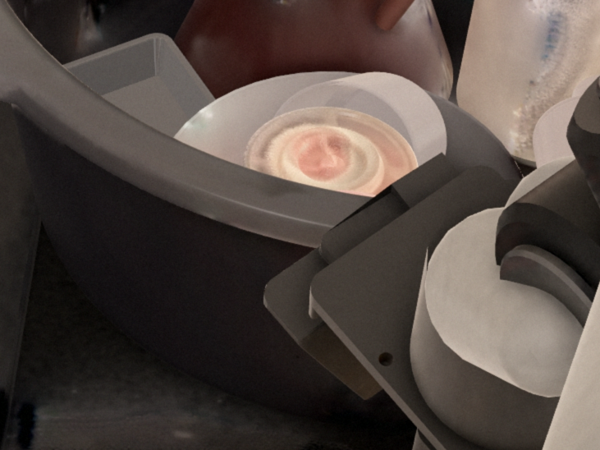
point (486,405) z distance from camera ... 53 centimetres.
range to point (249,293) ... 78 centimetres.
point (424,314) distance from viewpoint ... 53 centimetres.
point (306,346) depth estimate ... 60 centimetres.
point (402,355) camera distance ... 56 centimetres.
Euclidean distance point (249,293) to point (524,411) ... 26 centimetres.
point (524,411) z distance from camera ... 53 centimetres.
